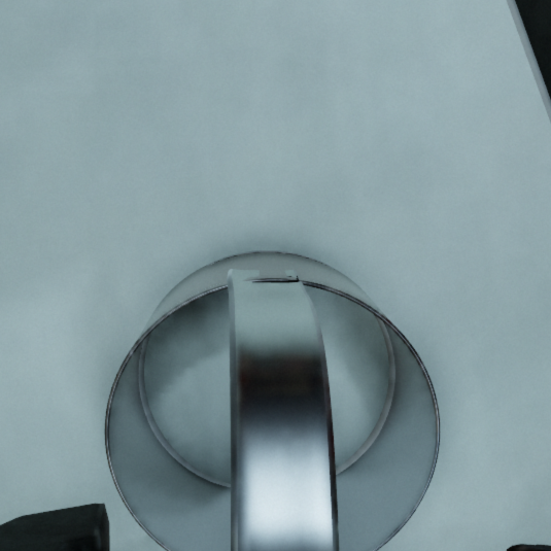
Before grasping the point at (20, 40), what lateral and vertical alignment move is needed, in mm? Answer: Needs 51 mm left and 65 mm up to point at the point at (20, 40).
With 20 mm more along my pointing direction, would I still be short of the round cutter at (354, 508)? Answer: Yep
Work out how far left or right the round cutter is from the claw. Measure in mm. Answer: 15 mm right or so.
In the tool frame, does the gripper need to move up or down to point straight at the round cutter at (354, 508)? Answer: For pointing at the round cutter at (354, 508), the required vertical shift in gripper coordinates is down.
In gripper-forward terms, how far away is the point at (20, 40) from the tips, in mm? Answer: 72 mm ahead.
